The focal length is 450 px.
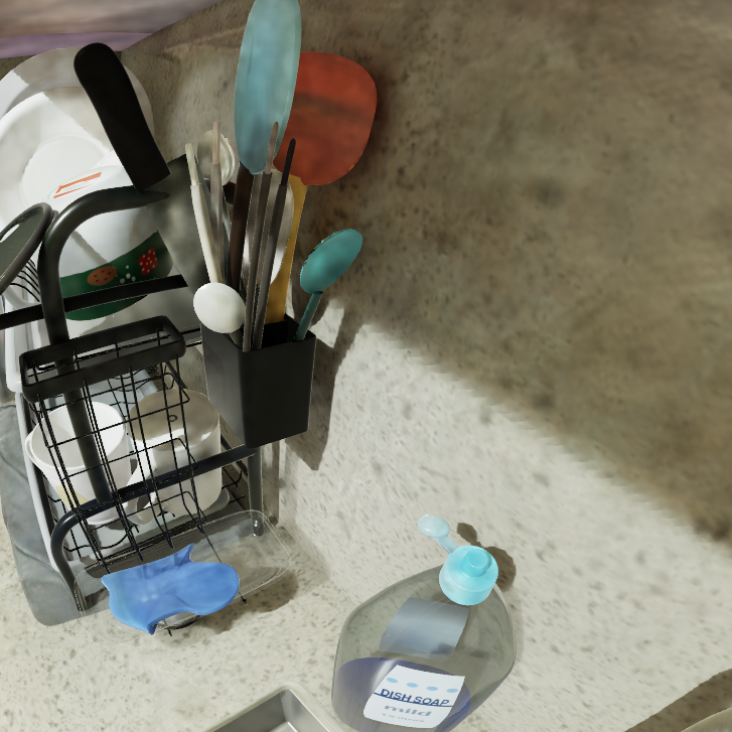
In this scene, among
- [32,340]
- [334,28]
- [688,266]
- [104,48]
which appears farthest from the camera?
[32,340]

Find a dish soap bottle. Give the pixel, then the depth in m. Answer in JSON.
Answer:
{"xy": [397, 662], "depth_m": 0.238}

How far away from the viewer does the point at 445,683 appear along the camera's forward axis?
241 millimetres

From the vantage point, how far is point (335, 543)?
443mm

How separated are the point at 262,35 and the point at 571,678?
446mm

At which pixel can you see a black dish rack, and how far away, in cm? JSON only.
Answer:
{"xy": [281, 395], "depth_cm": 32.5}

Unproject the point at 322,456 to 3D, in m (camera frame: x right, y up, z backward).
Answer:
(-0.040, -0.083, -0.410)

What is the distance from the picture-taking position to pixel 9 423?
1.880 feet

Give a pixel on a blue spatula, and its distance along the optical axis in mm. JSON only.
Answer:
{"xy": [254, 118], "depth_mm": 214}

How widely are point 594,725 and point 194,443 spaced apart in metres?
0.425

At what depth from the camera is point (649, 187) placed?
6.01 inches

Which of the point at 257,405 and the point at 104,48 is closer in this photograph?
the point at 104,48

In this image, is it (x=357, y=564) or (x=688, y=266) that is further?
(x=357, y=564)

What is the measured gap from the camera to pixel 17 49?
49.6 cm

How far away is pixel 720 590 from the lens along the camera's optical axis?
16.1cm

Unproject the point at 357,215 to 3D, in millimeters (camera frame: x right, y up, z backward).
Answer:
(-6, 100, -292)

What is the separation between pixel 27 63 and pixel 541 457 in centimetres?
72.8

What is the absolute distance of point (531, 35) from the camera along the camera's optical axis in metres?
0.167

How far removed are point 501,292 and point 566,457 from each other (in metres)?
0.094

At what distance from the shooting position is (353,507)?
395 millimetres

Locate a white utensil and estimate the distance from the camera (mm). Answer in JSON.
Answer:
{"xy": [211, 301], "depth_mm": 259}
